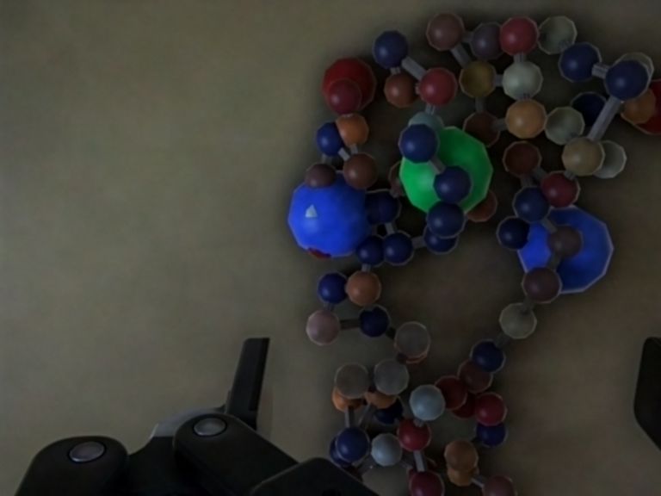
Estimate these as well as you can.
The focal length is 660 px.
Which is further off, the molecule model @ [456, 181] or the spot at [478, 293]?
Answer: The spot at [478, 293].
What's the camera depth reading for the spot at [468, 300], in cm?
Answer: Approx. 17.7 cm.
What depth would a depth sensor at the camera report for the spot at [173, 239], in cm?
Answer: Approx. 17.3 cm.
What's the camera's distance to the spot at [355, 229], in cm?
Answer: Approx. 16.0 cm.
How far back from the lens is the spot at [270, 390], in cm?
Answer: Approx. 15.1 cm.
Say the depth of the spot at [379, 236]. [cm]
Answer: Approx. 16.8 cm.
